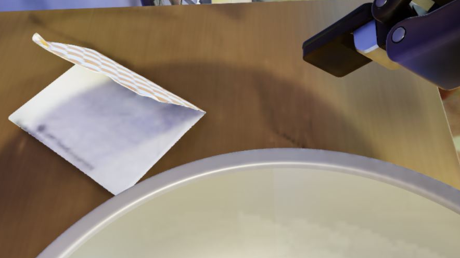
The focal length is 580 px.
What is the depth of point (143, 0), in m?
0.833
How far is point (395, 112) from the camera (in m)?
0.311
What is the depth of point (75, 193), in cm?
29.2
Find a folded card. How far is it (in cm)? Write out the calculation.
Pixel: (115, 141)
Edge pixels: (70, 162), (123, 66)
Apparent span = sqrt((123 - 70)^2 + (162 - 66)^2) = 110 px
Real span ≈ 6.2 cm
Depth = focal length * real span / apparent span = 580 * 6.2 / 110 = 32.7 cm
